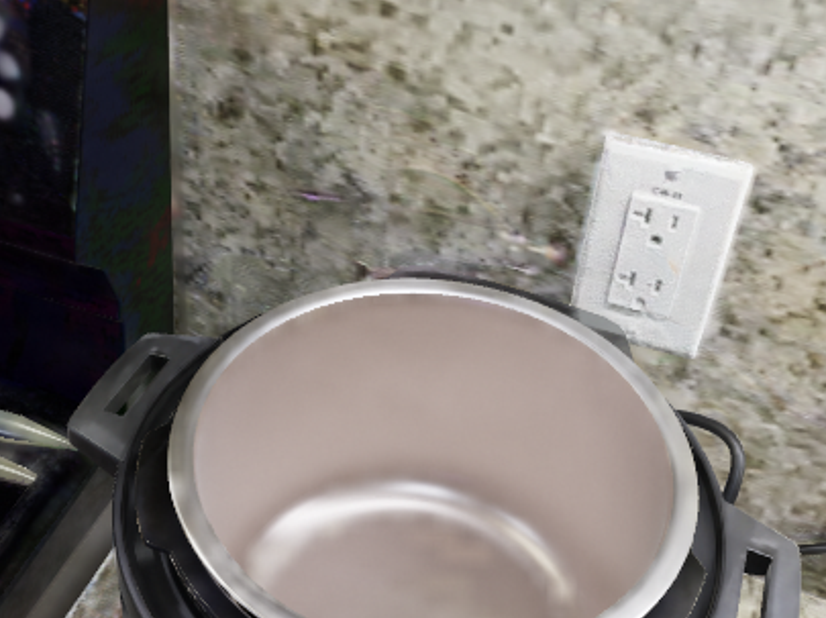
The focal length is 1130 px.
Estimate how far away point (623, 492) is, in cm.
48.2
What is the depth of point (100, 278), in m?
0.559
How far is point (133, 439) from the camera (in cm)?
44.8
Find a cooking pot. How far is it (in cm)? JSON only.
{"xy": [353, 415], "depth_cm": 53.9}
